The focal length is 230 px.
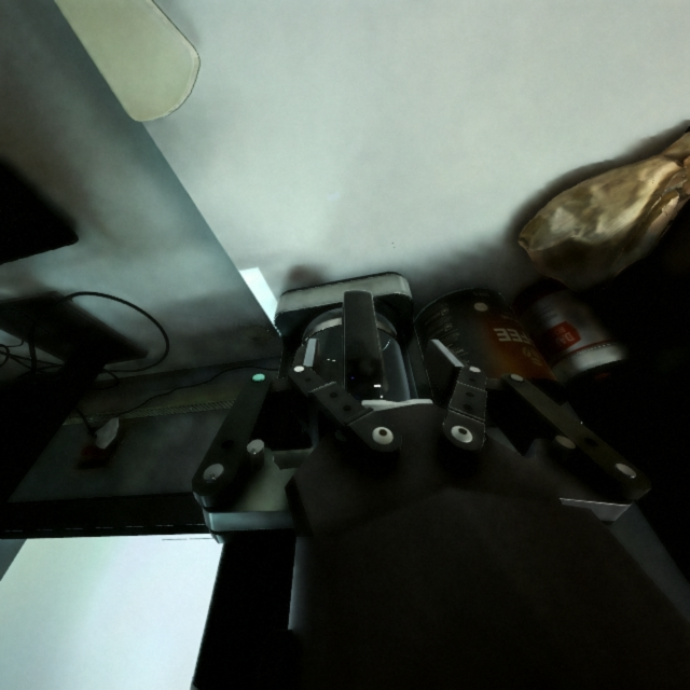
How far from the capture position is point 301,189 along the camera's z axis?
0.796ft

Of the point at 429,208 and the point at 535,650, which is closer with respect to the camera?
the point at 535,650

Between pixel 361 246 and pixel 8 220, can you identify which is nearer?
pixel 361 246

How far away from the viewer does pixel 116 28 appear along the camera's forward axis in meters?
0.156

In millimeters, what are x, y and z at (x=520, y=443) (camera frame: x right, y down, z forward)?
(80, 45, 106)

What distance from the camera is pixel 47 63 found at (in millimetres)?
255

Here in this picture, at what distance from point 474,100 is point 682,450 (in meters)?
0.428

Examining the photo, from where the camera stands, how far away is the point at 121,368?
29.37 inches

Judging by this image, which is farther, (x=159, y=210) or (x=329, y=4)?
(x=159, y=210)

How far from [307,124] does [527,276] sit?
341 mm

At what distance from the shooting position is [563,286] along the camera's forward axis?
0.322 metres

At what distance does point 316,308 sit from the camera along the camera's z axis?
315mm

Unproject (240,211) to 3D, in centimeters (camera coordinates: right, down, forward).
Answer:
(-11.7, -14.9, 25.9)

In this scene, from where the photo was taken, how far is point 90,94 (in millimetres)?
274

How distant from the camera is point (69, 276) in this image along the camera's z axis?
1.547ft

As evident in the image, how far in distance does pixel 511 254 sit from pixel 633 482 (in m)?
0.319

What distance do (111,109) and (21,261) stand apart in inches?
15.41
